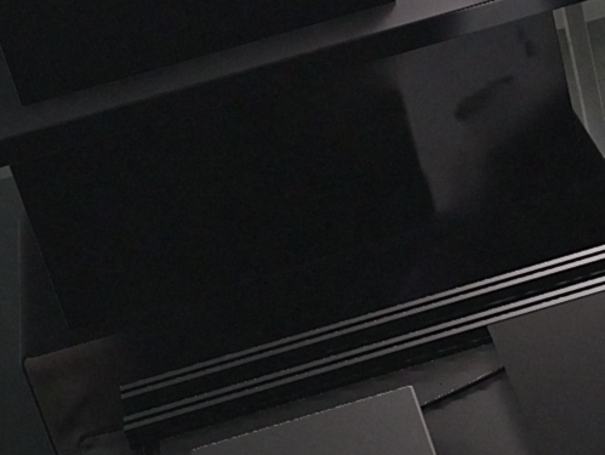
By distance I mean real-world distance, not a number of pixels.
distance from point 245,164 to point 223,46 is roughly 0.2 metres
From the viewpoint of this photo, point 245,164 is 3.4 metres away.
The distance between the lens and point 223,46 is 3.4 metres.
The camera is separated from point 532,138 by 3.5 metres.
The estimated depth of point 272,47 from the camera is 3.3 metres.
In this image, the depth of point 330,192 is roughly 3.5 metres.
